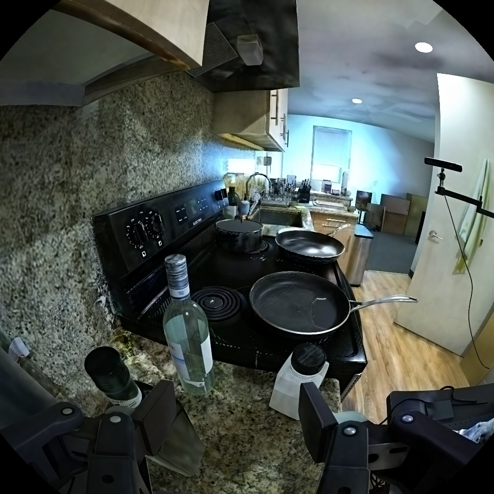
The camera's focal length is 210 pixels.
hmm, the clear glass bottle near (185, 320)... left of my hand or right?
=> left
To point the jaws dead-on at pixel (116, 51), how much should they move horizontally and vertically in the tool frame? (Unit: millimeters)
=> 201 to the left; 394 up
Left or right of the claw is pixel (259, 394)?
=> right
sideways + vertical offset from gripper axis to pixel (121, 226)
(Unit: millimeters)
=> 274 to the left; 164 up
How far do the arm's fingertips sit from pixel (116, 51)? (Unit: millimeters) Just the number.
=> 444
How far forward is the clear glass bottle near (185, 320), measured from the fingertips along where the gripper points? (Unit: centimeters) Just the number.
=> 19.9
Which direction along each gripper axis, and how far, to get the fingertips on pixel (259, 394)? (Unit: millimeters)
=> 31 to the right; 195 down; 309 forward
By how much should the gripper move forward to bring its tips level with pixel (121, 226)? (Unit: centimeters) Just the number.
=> 30.7
